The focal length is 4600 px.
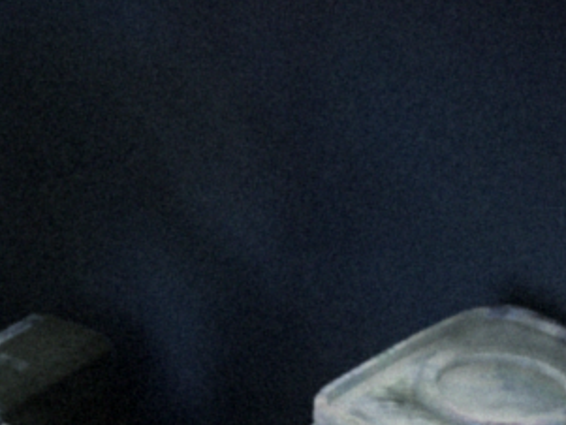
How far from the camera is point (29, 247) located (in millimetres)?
3600

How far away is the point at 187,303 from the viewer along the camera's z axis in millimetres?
3503

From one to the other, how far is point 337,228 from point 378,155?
0.253ft

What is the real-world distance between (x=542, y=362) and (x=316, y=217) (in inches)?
11.24

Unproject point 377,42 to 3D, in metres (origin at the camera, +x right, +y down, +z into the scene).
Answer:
(0.067, -0.122, 3.301)

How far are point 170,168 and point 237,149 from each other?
0.074 meters

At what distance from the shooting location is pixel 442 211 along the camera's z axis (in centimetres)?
330.7

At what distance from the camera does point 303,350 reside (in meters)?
3.437

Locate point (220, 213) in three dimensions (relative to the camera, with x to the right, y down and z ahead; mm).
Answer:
(-47, 1, 3452)

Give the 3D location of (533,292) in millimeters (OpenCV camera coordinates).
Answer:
(178, 57, 3273)

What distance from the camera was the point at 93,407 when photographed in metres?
3.507

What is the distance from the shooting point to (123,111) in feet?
11.447

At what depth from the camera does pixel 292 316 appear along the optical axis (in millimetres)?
3435

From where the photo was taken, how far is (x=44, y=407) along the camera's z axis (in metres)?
3.442

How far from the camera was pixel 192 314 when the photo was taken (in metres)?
3.503
